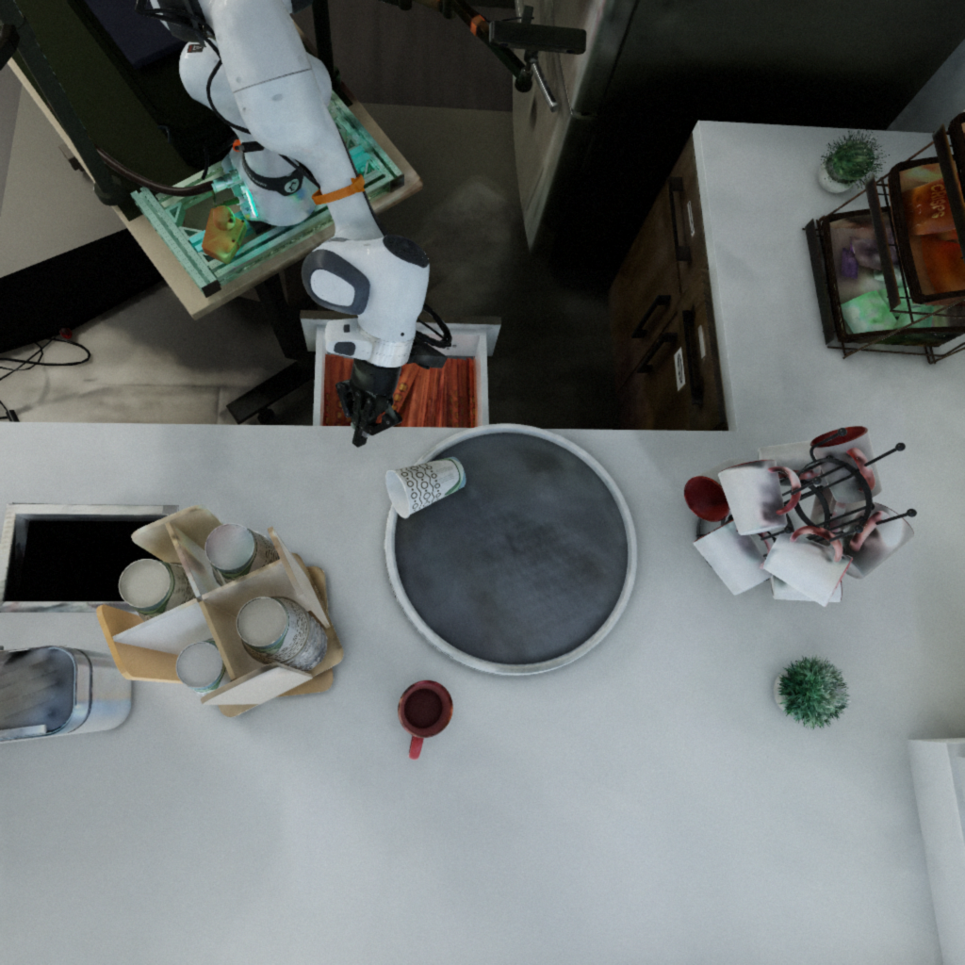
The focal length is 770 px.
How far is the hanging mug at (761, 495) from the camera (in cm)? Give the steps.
True size ≈ 11.1 cm
Opposite edges: (729, 506), (799, 482)
Size in the image = √((799 − 729)² + (506 − 482)²) = 74 px
Depth = focal length × true size / size in the image = 770 × 11.1 / 74 = 115.5 cm
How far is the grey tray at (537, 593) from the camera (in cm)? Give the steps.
True size ≈ 46.1 cm
Opposite edges: (384, 549), (636, 549)
Size in the image = 636 − 384 = 252 px
Depth = focal length × true size / size in the image = 770 × 46.1 / 252 = 140.9 cm
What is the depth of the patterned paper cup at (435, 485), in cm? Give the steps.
True size ≈ 13.9 cm
Opposite edges: (389, 495), (465, 480)
Size in the image = √((465 − 389)² + (495 − 480)²) = 77 px
Depth = focal length × true size / size in the image = 770 × 13.9 / 77 = 139.0 cm
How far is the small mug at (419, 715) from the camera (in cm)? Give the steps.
True size ≈ 8.1 cm
Opposite edges: (400, 698), (439, 733)
Size in the image = √((439 − 400)² + (733 − 698)²) = 52 px
Depth = focal length × true size / size in the image = 770 × 8.1 / 52 = 119.9 cm
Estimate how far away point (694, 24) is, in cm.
164.3
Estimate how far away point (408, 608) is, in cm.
133.5
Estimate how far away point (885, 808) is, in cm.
136.9
